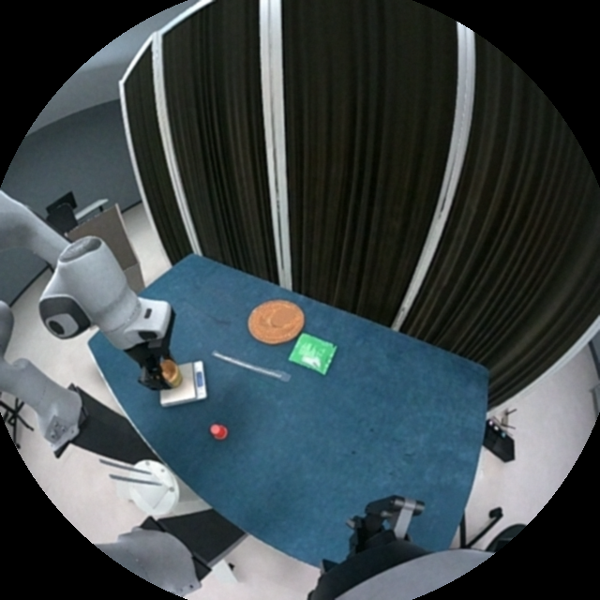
The estimated depth of the green packet at (312, 355) from the camera is 52.5 centimeters.
Between the woven round coaster at (275, 321) and the plastic wrapped straw at (278, 373), the object deeper in the scene is the woven round coaster.
The depth at pixel (287, 347) is 55.0 centimeters.
Relative to the camera, pixel (79, 235) sits at a depth of 96.5 centimeters.
A string stretched from the plastic wrapped straw at (278, 373) to the green packet at (312, 355) would measure 9.3 centimeters.
Pixel (197, 524) lies at roughly 29.9 centimeters from the camera.
